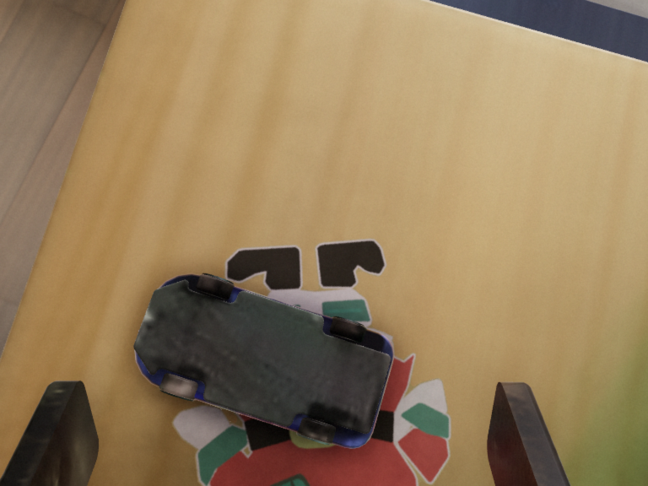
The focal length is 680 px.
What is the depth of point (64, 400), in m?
0.13
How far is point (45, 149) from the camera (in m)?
1.18
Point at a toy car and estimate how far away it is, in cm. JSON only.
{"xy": [291, 381], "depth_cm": 17.9}
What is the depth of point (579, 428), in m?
0.21
